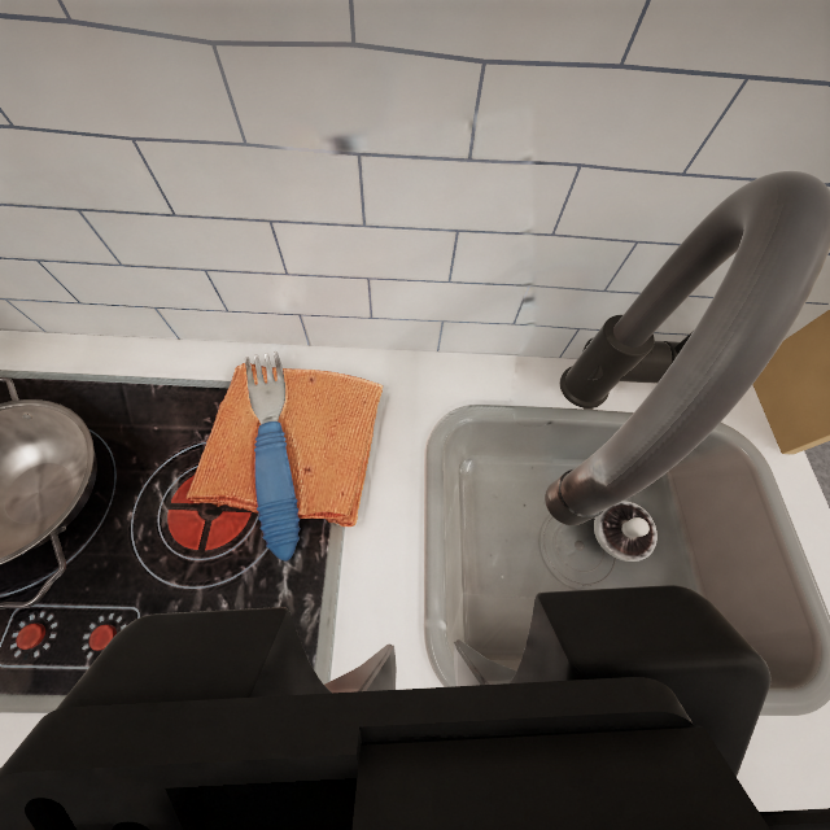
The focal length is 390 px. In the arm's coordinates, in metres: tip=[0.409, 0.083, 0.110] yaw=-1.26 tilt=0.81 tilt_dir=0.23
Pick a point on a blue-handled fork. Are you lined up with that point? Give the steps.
Blue-handled fork: pixel (283, 520)
Going straight down, the gripper lands at: (412, 637)
Offset right in the picture: about -0.073 m
Offset up in the picture: about 0.064 m
Picture right, in the arm's axes = (cos(yaw), sin(yaw)) = (cos(-1.26), sin(-1.26)) = (0.306, -0.952)
Picture up, in the arm's axes = (-sin(yaw), cos(yaw)) = (0.952, 0.306)
Move = offset right * picture right + offset up * picture up = -0.073 * (0.306, -0.952) + 0.064 * (0.952, 0.306) = (0.039, 0.089) m
New position = tip + move = (0.409, 0.083) + (0.039, 0.089) = (0.448, 0.172) m
Distance to move = sqrt(0.039^2 + 0.089^2) = 0.097 m
Lined up (within 0.02 m)? 0.097 >= 0.02, so no
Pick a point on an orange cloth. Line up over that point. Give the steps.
Orange cloth: pixel (322, 445)
Going straight down, the gripper lands at: (412, 637)
Offset right in the picture: about -0.054 m
Offset up in the picture: about 0.113 m
Picture right, in the arm's axes = (cos(yaw), sin(yaw)) = (cos(-1.26), sin(-1.26)) = (0.306, -0.952)
Picture up, in the arm's axes = (-sin(yaw), cos(yaw)) = (0.952, 0.306)
Move = offset right * picture right + offset up * picture up = -0.054 * (0.306, -0.952) + 0.113 * (0.952, 0.306) = (0.091, 0.086) m
New position = tip + move = (0.409, 0.083) + (0.091, 0.086) = (0.500, 0.169) m
Distance to move = sqrt(0.091^2 + 0.086^2) = 0.125 m
Lined up before the move (within 0.02 m)? 0.125 >= 0.02, so no
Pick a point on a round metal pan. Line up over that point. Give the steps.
Round metal pan: pixel (34, 435)
Going straight down, the gripper lands at: (412, 637)
Offset right in the picture: about -0.234 m
Offset up in the picture: about 0.125 m
Picture right, in the arm's axes = (cos(yaw), sin(yaw)) = (cos(-1.26), sin(-1.26)) = (0.306, -0.952)
Picture up, in the arm's axes = (-sin(yaw), cos(yaw)) = (0.952, 0.306)
Move = offset right * picture right + offset up * picture up = -0.234 * (0.306, -0.952) + 0.125 * (0.952, 0.306) = (0.047, 0.261) m
New position = tip + move = (0.409, 0.083) + (0.047, 0.261) = (0.456, 0.344) m
Distance to move = sqrt(0.047^2 + 0.261^2) = 0.265 m
Lined up before the move (within 0.02 m)? 0.265 >= 0.02, so no
